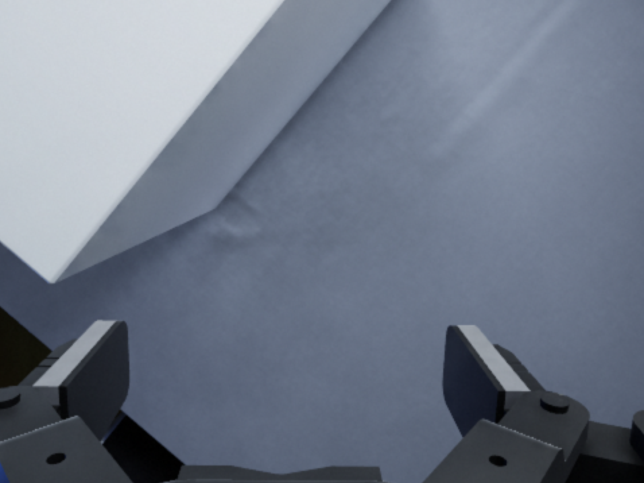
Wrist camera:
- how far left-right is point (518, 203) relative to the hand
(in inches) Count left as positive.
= -7.0
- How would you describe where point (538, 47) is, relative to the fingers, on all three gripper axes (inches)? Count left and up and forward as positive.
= (-7.4, +4.5, +11.1)
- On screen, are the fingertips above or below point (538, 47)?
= below
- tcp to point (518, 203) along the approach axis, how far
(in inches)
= 10.8
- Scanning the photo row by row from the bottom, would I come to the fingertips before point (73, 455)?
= no
